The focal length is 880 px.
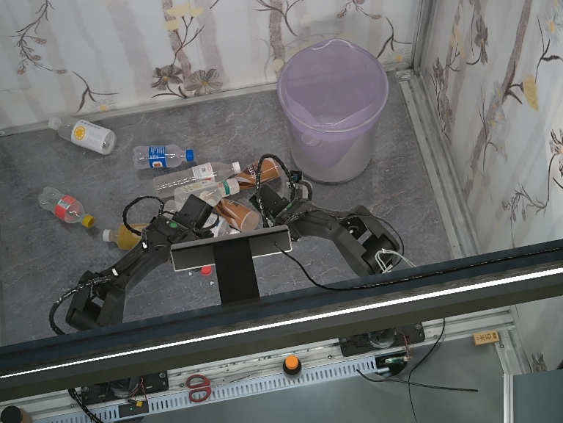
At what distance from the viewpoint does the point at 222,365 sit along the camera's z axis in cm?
207.4

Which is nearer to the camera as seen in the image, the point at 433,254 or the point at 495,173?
the point at 495,173

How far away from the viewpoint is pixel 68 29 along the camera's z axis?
7.040 feet

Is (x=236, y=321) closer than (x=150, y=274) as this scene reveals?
Yes

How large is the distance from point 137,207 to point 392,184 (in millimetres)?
663

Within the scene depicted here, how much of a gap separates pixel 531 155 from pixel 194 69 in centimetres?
98.2

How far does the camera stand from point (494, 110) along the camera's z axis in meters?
1.950

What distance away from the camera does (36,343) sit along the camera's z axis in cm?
111.6

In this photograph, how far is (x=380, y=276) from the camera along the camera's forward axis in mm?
1144

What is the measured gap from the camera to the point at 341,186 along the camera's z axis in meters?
2.281

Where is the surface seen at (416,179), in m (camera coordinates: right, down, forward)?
(0.352, -0.083, 2.284)

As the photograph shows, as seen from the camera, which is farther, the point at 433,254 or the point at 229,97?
the point at 229,97

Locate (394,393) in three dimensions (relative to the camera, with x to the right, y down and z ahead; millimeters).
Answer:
(258, 418, 2014)

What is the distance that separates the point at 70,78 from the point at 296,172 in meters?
0.676

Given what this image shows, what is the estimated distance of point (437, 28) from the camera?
89.73 inches

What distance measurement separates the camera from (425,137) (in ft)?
7.785

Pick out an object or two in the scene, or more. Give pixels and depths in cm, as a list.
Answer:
- small wooden block [479, 340]: 205.5 cm
- purple container [355, 92]: 221.7 cm
- bin [319, 160]: 217.6 cm
- clear plastic bottle [100, 141]: 229.4 cm

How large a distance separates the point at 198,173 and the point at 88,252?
341mm
